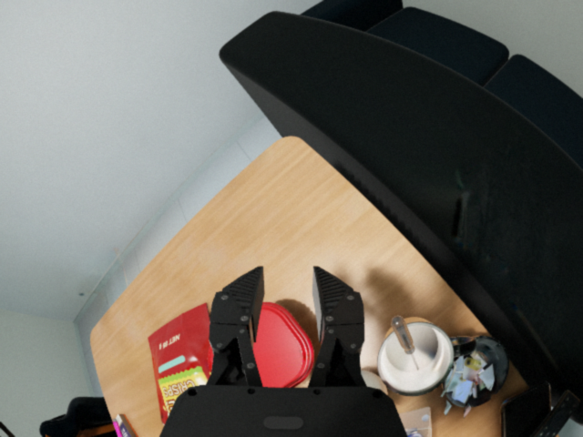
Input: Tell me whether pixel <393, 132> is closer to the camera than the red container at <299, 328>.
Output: no
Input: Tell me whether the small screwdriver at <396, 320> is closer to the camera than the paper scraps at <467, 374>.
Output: yes
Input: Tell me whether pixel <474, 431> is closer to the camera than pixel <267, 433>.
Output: no
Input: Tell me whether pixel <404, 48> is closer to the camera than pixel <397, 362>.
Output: no
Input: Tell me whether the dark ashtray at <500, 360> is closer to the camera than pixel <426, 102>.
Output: yes
